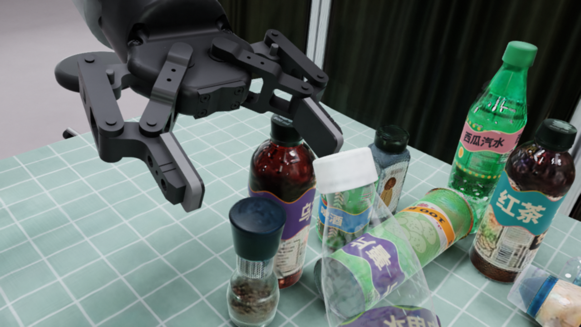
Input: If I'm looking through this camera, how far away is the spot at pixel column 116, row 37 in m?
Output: 0.274
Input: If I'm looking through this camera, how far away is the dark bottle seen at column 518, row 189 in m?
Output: 0.448
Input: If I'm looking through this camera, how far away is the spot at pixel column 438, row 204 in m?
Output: 0.508
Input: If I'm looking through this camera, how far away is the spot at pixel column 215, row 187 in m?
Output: 0.603
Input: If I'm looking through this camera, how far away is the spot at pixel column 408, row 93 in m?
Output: 0.972
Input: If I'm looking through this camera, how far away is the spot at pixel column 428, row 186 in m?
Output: 0.650
